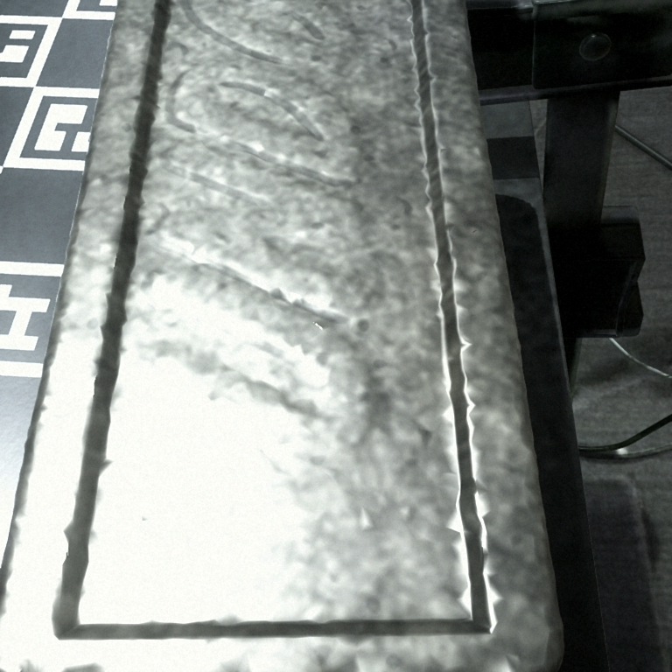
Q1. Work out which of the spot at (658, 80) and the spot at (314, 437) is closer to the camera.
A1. spot at (314, 437)

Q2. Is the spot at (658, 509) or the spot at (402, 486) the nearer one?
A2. spot at (402, 486)

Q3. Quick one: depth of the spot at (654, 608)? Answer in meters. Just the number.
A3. 0.812

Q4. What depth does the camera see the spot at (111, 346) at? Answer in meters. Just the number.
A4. 0.078

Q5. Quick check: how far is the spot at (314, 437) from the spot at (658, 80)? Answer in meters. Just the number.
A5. 0.132

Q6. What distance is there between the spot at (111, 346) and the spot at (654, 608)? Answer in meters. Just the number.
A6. 0.876

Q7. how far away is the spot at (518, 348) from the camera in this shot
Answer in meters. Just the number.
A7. 0.077

